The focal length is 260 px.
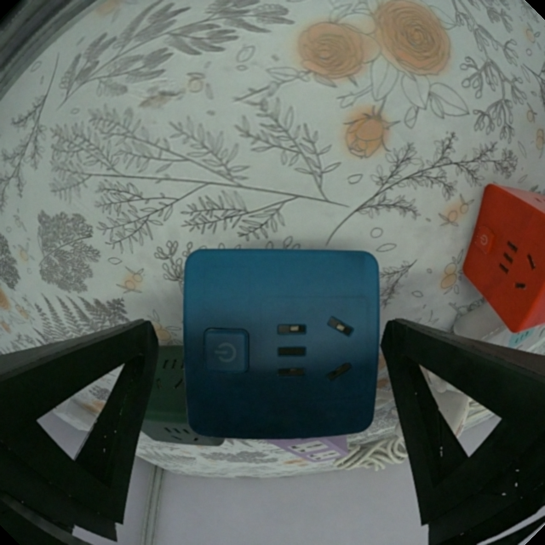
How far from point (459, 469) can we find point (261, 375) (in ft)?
0.200

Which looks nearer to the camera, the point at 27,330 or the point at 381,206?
the point at 381,206

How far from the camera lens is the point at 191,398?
0.068 meters

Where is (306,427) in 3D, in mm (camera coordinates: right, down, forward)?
(10, 47, 67)

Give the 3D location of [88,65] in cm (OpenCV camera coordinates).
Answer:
(-8.3, -9.4, 6.6)

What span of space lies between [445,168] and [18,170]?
0.235 m

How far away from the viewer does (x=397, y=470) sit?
379 mm

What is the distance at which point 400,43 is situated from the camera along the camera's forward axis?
67mm

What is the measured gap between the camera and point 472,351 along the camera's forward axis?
4.4 cm

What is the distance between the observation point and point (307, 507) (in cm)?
36.9

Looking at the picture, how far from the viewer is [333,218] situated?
11.5 cm

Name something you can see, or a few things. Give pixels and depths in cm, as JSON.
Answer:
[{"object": "dark blue plug adapter", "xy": [312, 353], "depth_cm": 7.0}]

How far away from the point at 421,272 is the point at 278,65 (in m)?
0.130

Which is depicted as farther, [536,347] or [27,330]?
[536,347]

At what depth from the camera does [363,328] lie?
0.071 metres

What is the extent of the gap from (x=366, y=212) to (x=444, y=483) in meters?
0.111

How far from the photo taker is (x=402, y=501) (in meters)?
0.317

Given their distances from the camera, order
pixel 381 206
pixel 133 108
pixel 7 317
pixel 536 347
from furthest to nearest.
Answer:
1. pixel 536 347
2. pixel 7 317
3. pixel 381 206
4. pixel 133 108
